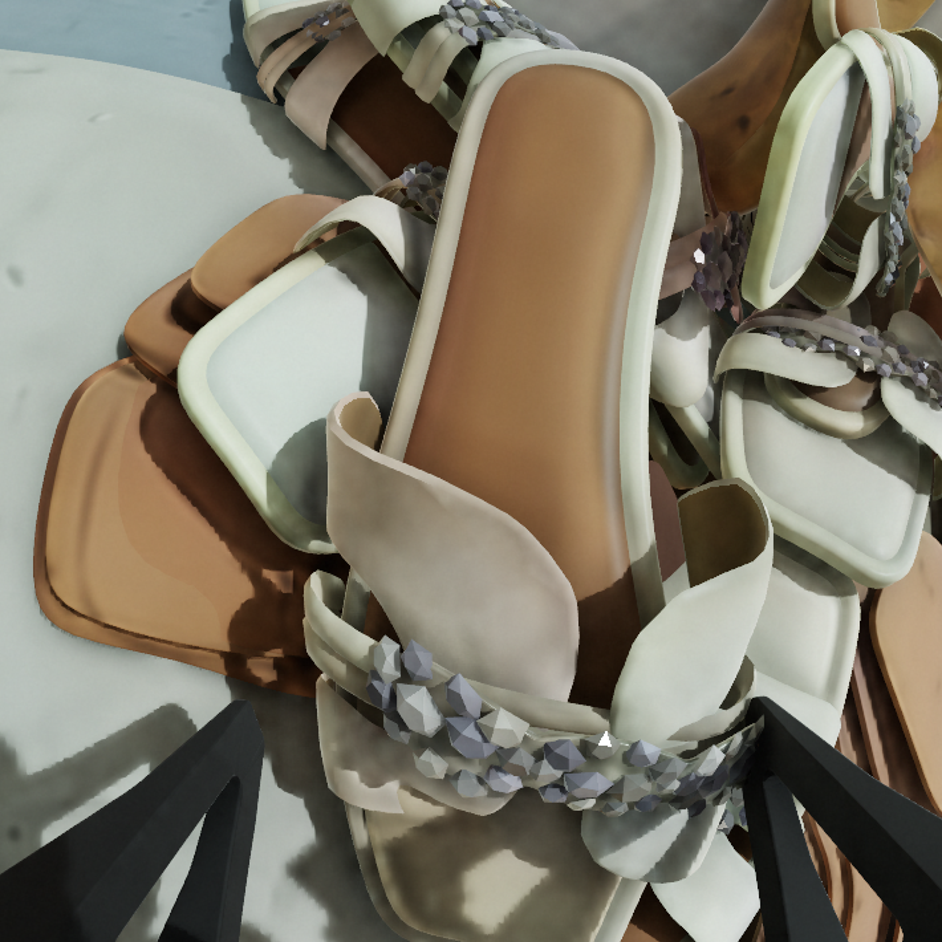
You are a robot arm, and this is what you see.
forward end effector travel left to the sandal located at column 499, row 470: 4 cm
depth at the spot at column 555, row 414: 13 cm
forward end effector travel left to the spot at column 143, row 657: 3 cm
required lateral move for the spot at column 555, row 414: right
